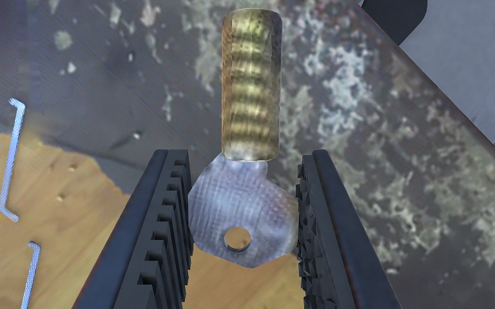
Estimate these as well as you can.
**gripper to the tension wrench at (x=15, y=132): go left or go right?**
left

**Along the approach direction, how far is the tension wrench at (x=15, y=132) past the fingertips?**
around 12.9 centimeters

